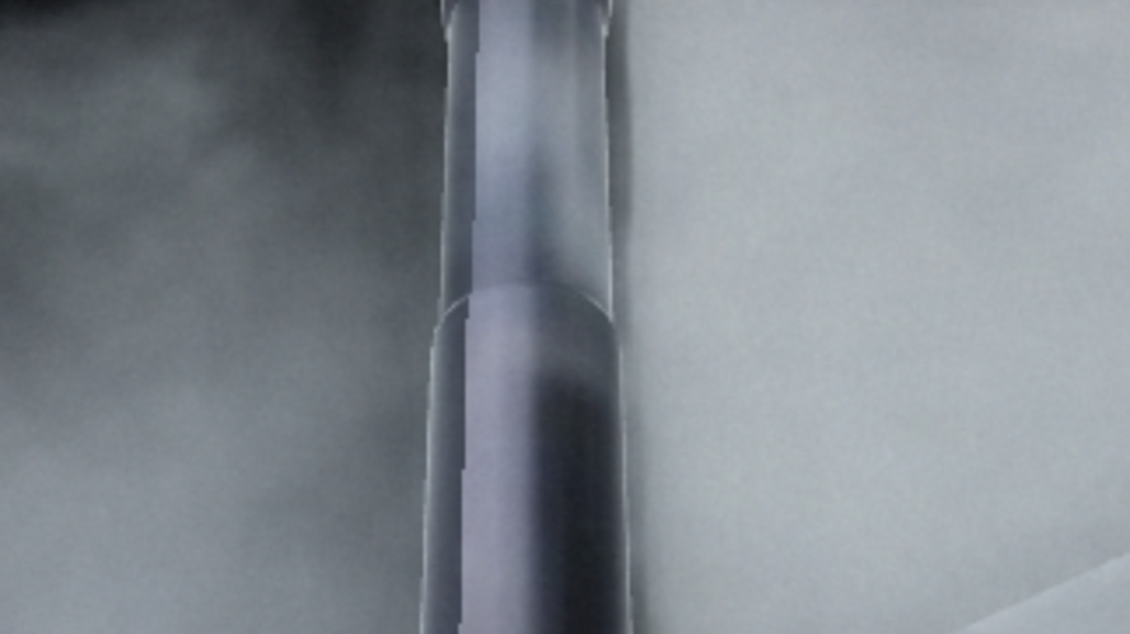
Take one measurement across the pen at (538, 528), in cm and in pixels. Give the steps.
Physical size ≈ 1.2 cm
Endpoints: (423, 528), (625, 528)
Size in the image = 625 - 423 = 202 px
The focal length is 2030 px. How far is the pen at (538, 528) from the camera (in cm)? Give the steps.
Depth = focal length · physical size / size in the image = 2030 · 1.2 / 202 = 12.1 cm
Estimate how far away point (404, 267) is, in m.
0.155
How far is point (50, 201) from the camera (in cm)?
15.9
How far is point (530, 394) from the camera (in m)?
0.123
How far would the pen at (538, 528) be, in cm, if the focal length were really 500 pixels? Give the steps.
Depth = focal length · physical size / size in the image = 500 · 1.2 / 202 = 3.0 cm
